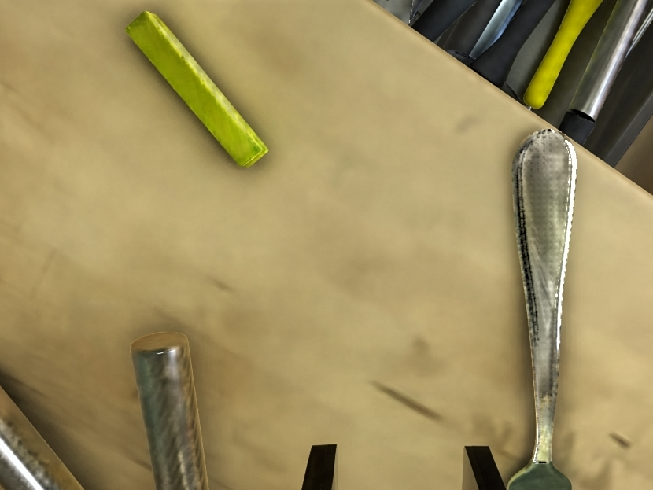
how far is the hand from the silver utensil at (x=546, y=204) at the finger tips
The fingertips are 10.5 centimeters from the silver utensil at (x=546, y=204).
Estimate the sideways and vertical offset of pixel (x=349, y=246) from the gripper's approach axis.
Aligning the claw with pixel (x=349, y=246) in gripper coordinates takes 1.6 centimeters left and 5.1 centimeters up.
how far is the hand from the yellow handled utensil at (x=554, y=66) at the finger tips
The fingertips are 27.8 centimeters from the yellow handled utensil at (x=554, y=66).
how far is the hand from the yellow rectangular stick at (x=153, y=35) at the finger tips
The fingertips are 15.4 centimeters from the yellow rectangular stick.
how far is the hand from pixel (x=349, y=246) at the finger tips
The fingertips are 8.5 centimeters from pixel (x=349, y=246).
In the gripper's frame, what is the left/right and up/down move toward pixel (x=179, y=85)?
To center pixel (x=179, y=85) on the tool axis, the gripper moves 7.1 centimeters left and 10.8 centimeters up.
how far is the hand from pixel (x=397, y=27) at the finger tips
The fingertips are 14.0 centimeters from pixel (x=397, y=27).
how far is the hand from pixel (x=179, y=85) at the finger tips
The fingertips are 13.9 centimeters from pixel (x=179, y=85).
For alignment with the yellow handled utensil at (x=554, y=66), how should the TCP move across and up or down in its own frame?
The alignment correction needed for the yellow handled utensil at (x=554, y=66) in the tool frame is 10.3 centimeters right and 13.3 centimeters up.
